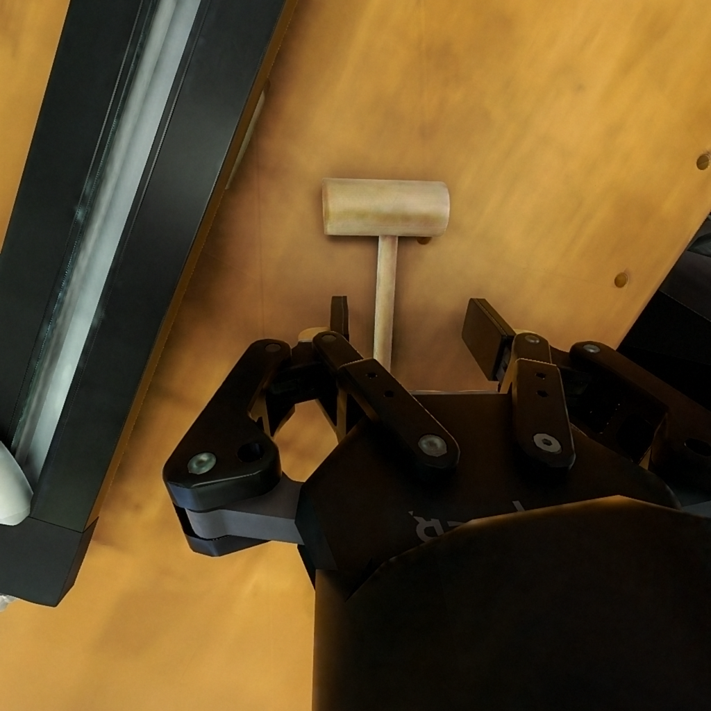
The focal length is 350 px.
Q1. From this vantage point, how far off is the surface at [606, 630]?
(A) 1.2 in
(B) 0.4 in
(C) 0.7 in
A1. (A) 1.2 in

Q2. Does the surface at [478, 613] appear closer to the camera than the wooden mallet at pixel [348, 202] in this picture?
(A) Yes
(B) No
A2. (A) Yes

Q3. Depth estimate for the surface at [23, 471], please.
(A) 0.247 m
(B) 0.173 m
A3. (B) 0.173 m

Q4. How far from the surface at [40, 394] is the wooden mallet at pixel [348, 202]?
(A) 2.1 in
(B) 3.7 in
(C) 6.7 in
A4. (C) 6.7 in

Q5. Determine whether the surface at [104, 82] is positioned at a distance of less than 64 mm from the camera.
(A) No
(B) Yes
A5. (A) No

